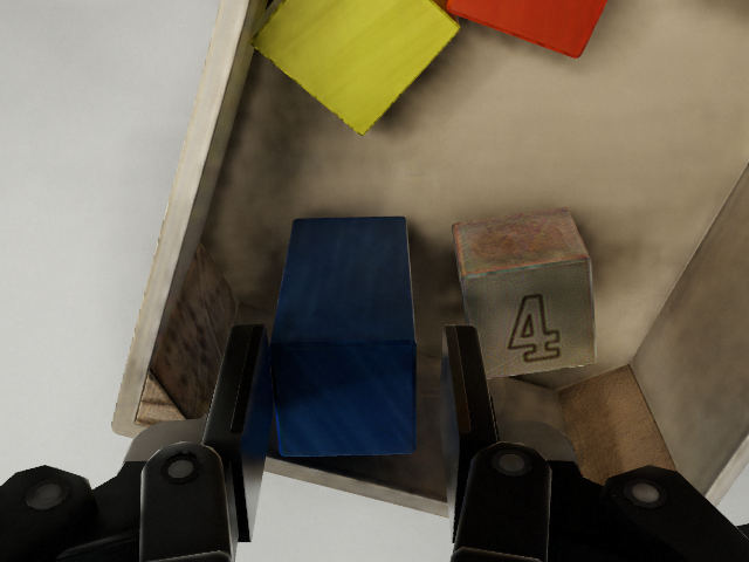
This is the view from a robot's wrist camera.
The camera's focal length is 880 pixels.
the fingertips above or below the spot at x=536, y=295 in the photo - below
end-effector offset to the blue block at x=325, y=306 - 0.006 m to the left, 0.005 m up and 0.012 m forward
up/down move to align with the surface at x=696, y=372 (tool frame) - 0.023 m down
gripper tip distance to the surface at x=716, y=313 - 0.092 m
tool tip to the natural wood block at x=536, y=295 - 0.049 m
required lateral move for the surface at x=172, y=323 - left
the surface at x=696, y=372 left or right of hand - right
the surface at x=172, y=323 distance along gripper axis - 0.018 m
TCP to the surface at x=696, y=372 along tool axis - 0.027 m
